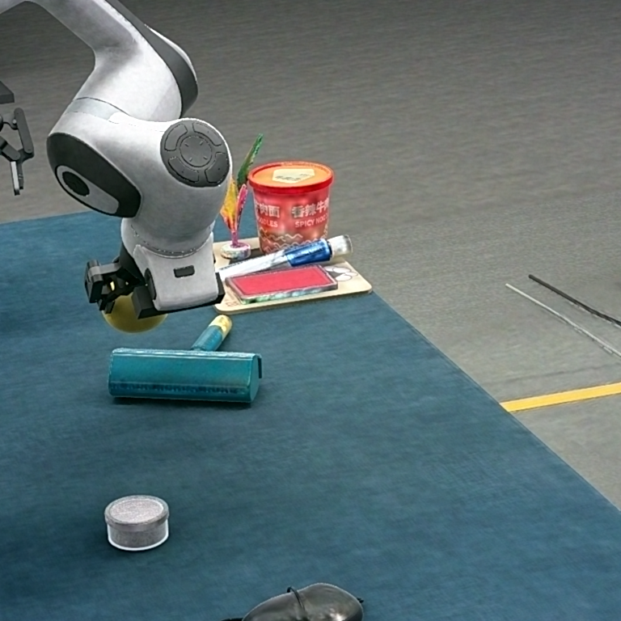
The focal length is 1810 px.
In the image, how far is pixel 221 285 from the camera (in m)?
1.847

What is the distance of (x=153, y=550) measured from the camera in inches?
69.56

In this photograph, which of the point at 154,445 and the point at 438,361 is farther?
the point at 438,361

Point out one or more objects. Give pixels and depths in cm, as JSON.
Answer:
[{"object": "teal lint roller", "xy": [207, 365], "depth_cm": 207.2}, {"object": "beige board", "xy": [349, 288], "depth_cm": 239.6}, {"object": "colourful ornament", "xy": [233, 207], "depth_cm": 250.4}]

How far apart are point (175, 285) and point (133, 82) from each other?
0.207 m

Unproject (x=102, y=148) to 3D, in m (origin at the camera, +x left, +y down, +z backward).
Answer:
(0.197, -0.153, -1.713)

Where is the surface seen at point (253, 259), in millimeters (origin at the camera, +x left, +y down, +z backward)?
(78, -70, -2468)

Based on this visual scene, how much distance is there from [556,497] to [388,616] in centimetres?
28.5

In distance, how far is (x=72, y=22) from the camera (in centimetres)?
175.1

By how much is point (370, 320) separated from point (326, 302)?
8.7cm

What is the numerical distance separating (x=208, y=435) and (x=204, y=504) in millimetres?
163

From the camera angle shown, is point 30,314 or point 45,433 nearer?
point 45,433

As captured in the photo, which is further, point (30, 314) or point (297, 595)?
point (30, 314)

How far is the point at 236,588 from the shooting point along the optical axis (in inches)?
66.70

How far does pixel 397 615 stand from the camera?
164.0 cm

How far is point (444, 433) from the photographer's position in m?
1.992

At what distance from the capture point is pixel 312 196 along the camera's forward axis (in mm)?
2479

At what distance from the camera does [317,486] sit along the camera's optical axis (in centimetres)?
188.2
